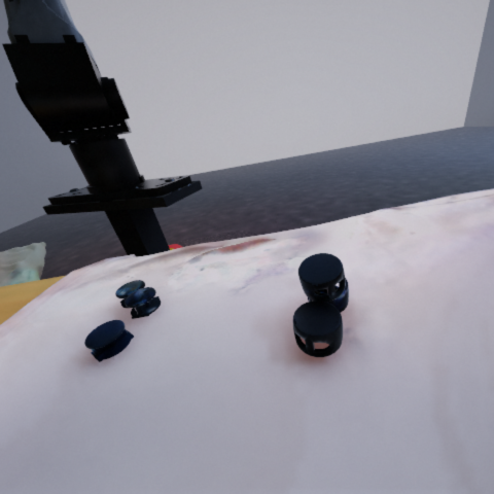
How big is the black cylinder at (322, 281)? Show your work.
Actual size ~ 1.8 cm
Edge pixels: (322, 253), (322, 301)
Size in pixels = 301 - 253 = 48 px
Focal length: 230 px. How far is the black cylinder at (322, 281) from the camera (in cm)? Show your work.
Distance from the camera = focal length * actual size / size in pixels = 230 * 1.8 / 48 = 8.6 cm
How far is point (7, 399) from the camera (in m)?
0.077
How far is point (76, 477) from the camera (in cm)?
5.6
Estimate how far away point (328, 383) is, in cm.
6.7
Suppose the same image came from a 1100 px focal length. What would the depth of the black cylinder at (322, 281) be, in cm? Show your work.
Distance from the camera = focal length * actual size / size in pixels = 1100 * 1.8 / 48 = 41.2 cm
